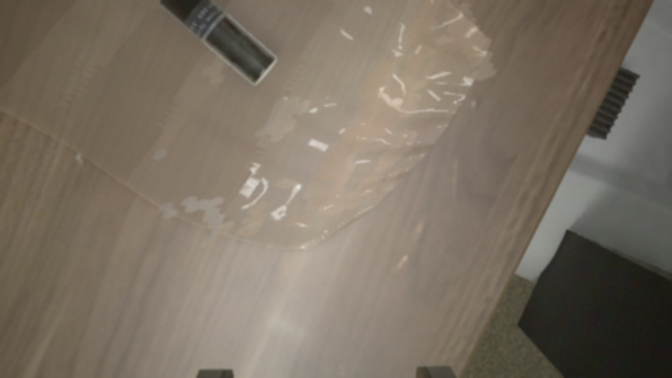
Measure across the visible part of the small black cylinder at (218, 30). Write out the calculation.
True size ≈ 1.9 cm
Endpoints: (206, 45), (231, 17)
Size in the image = √((231 − 206)² + (45 − 17)²) = 38 px
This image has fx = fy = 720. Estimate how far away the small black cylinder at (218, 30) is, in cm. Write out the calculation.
Distance = focal length × true size / size in the image = 720 × 1.9 / 38 = 36.0 cm
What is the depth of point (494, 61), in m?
0.374
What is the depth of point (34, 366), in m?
0.387
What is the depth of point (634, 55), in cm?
90.2
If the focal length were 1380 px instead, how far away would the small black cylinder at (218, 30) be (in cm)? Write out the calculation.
Distance = focal length × true size / size in the image = 1380 × 1.9 / 38 = 69.0 cm
